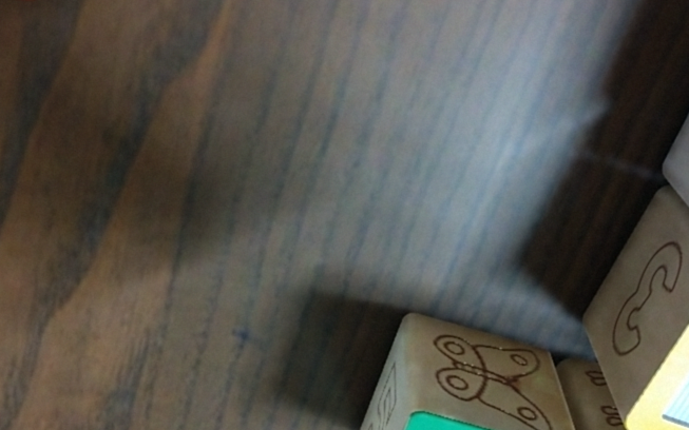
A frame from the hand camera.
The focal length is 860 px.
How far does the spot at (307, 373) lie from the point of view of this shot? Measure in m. Approximately 0.163 meters.
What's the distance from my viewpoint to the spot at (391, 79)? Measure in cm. It's 14.0 centimeters away.
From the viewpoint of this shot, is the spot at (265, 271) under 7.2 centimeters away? no
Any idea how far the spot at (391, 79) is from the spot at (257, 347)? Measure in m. About 0.056 meters apart.
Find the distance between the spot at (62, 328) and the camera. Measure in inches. It's roughly 6.4 inches from the lens.
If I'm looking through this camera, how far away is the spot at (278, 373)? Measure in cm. Maybe 16.4 centimeters.
